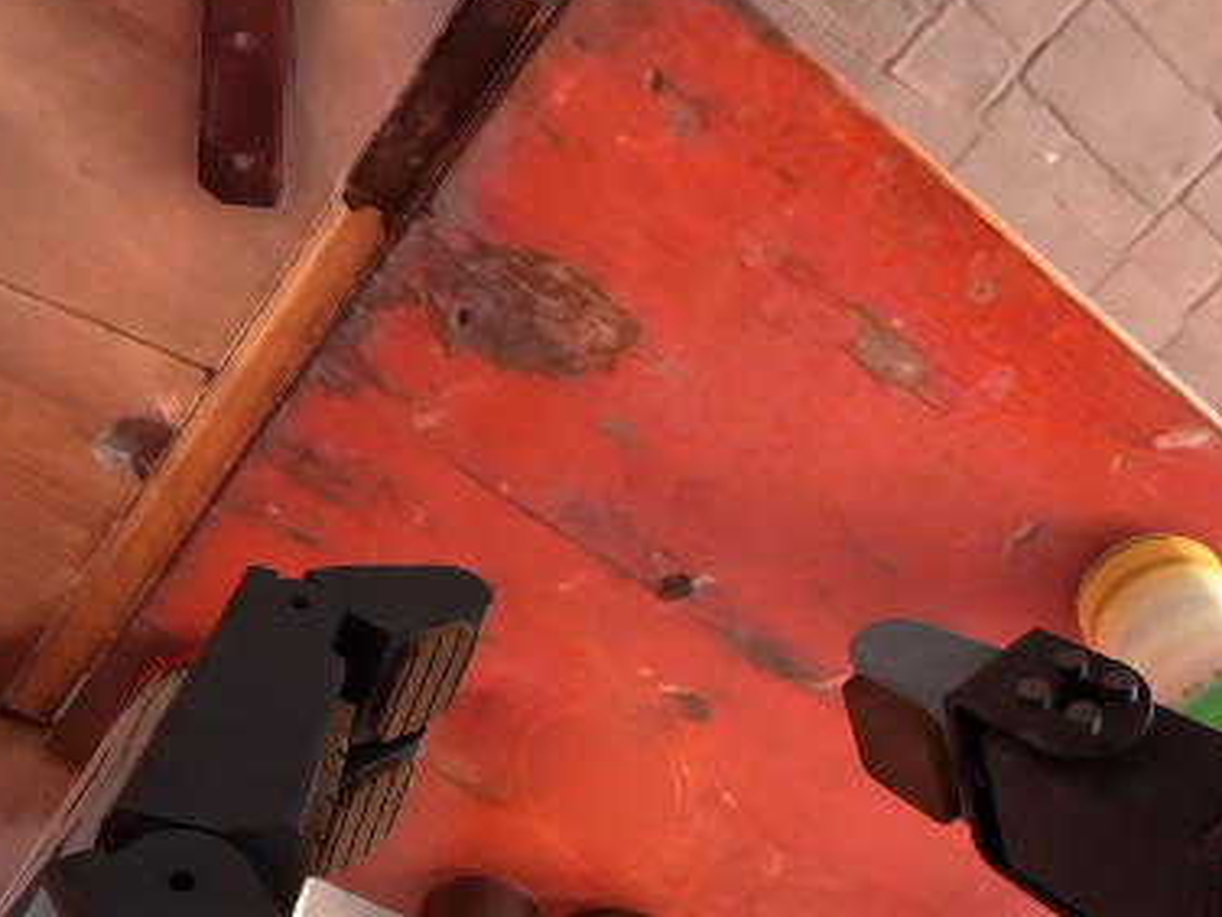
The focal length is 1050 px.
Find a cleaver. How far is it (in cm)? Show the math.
Position in the image: (264, 24)
Endpoints: (199, 94), (295, 94)
Apparent size = 295 − 199 = 96 px
True size ≈ 3.1 cm
Distance from the camera = focal length × true size ÷ apparent size = 1050 × 3.1 ÷ 96 = 33.9 cm
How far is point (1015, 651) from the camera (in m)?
0.137
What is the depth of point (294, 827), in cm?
10.2
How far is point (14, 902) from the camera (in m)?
0.347
